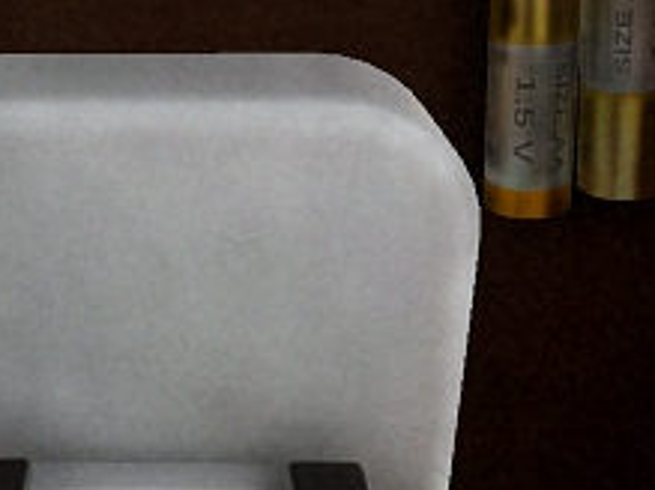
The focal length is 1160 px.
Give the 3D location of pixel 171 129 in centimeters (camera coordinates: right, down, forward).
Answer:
(-1.3, -1.0, 9.9)

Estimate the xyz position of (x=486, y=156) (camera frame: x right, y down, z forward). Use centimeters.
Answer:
(2.6, -1.5, 20.2)

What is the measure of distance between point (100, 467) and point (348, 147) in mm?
40

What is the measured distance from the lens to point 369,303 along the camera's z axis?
0.358 ft

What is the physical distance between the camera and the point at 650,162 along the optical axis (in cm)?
19.9

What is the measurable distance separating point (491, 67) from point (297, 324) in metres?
0.098

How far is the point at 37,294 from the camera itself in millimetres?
105

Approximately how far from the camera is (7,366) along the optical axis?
0.353 ft

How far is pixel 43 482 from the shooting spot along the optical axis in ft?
0.361

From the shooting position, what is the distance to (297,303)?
108mm

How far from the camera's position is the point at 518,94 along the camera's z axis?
7.57 inches

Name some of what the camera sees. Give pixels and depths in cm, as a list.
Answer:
- white power adapter [148,360]: 10.9 cm
- small cylinder [632,159]: 19.8 cm

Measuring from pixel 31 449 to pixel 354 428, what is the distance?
3.2 centimetres

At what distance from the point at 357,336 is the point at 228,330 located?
12 mm

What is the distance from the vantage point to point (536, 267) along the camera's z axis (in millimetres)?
219
